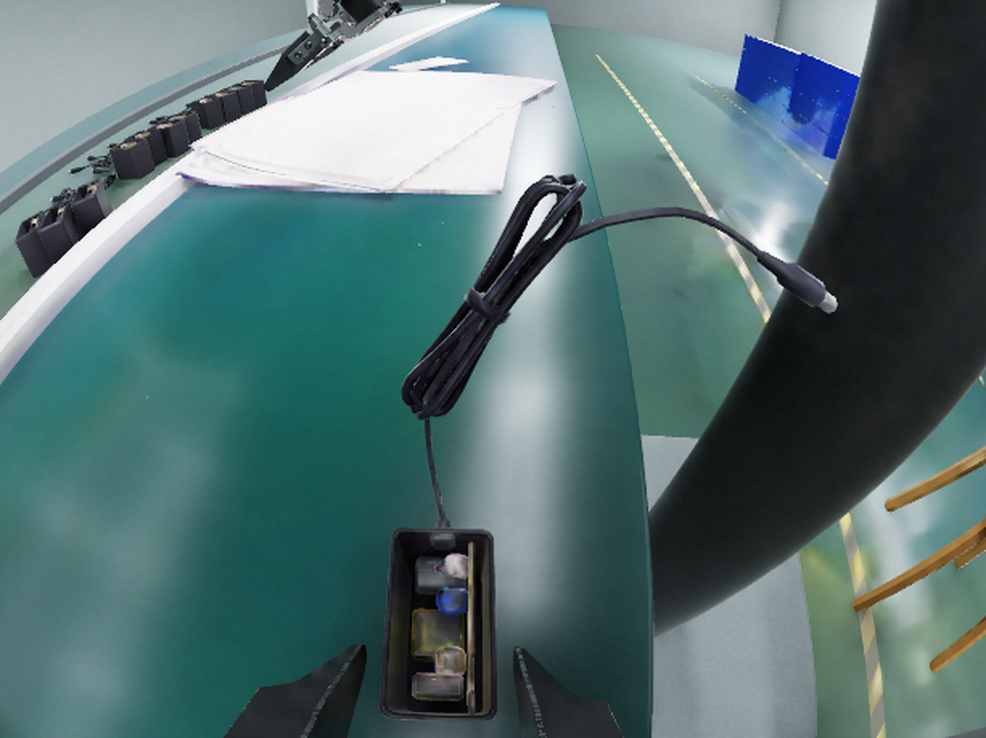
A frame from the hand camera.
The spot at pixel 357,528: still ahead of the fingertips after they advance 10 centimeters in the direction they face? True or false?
False
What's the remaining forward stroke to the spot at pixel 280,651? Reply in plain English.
2.4 centimeters from the fingertips.
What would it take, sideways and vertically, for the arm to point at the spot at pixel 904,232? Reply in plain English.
17.9 centimeters right and 12.1 centimeters up in the gripper's frame.
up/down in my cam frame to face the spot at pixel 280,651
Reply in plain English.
That's a move down.
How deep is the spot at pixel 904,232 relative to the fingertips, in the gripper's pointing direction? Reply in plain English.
It's 1.2 centimeters.
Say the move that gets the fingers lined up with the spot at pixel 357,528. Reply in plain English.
You'd go 3.2 centimeters left and 1.7 centimeters up.
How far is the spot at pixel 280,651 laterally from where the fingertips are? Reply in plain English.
For the spot at pixel 280,651: 5.3 centimeters left.
